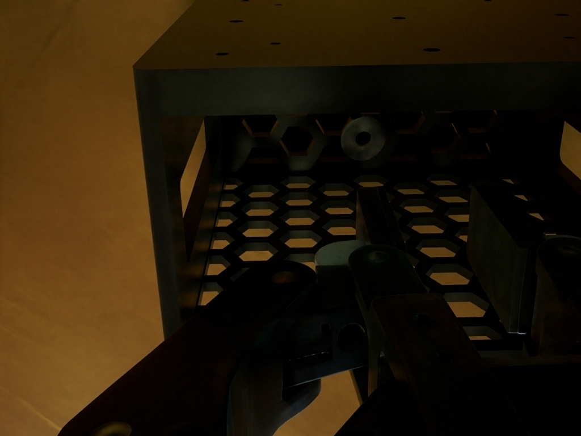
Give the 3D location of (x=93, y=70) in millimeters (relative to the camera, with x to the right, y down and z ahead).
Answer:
(-81, -61, 278)

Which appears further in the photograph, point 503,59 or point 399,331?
point 503,59

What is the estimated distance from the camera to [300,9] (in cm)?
22.3

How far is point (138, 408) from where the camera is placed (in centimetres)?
9.2

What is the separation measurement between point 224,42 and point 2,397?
0.857ft

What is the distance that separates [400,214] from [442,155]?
0.163 feet

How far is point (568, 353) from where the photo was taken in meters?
0.111

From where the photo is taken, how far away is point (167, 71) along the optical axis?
0.142m

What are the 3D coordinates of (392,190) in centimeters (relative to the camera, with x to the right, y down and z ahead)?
(4.1, -1.1, 27.2)

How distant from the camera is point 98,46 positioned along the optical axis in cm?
27.3

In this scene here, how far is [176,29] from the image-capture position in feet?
0.620

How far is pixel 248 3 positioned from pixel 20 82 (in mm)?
107

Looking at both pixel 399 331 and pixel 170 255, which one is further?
pixel 170 255

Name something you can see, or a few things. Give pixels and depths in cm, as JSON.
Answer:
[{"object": "washer", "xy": [348, 143], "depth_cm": 28.2}]

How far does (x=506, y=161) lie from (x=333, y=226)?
0.090 metres

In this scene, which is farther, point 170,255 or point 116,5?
point 116,5

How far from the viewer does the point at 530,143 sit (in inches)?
10.48

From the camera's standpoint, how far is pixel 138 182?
0.299 metres
